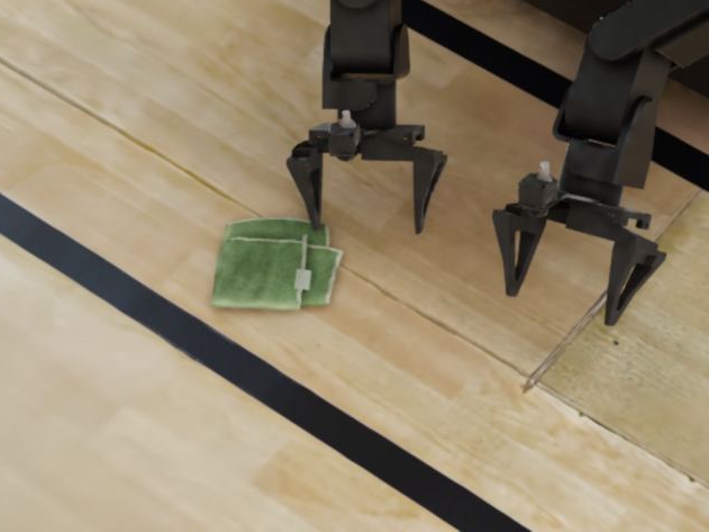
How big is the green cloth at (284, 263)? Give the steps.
Actual size: about 11.8 cm
Opposite edges: (216, 261), (338, 265)
Size in pixels = sqrt((338 - 216)^2 + (265 - 261)^2) = 122 px
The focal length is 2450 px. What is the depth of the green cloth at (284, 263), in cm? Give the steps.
Distance = focal length * actual size / size in pixels = 2450 * 11.8 / 122 = 237.0 cm
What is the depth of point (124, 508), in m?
2.226
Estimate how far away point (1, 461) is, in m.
2.262
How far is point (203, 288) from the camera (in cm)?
237.2
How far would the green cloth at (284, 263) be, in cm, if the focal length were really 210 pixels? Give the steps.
Distance = focal length * actual size / size in pixels = 210 * 11.8 / 122 = 20.3 cm
